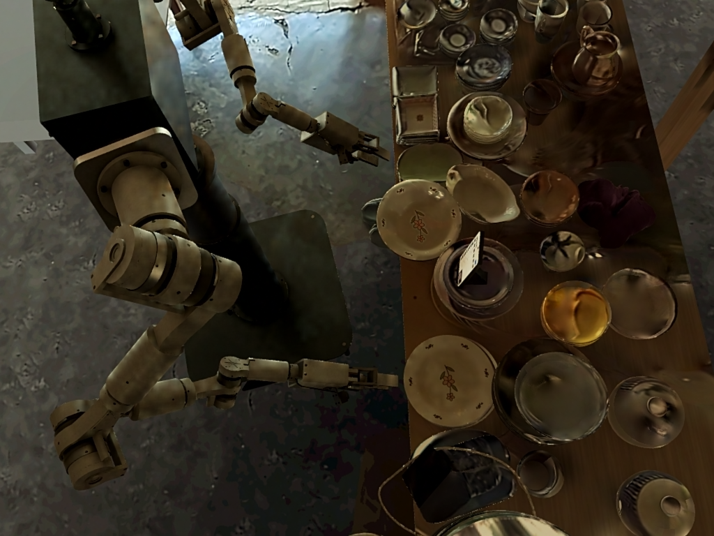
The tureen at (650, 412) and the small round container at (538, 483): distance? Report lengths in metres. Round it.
About 0.3 m.

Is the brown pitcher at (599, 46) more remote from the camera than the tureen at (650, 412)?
yes

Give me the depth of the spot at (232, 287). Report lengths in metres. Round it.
It's roughly 0.8 m from the lens.

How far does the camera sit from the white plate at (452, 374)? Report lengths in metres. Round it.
Looks like 1.3 m.

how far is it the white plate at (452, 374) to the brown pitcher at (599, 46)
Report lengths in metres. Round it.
Best guess: 0.9 m.

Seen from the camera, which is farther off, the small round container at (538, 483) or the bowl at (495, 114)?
The bowl is farther.

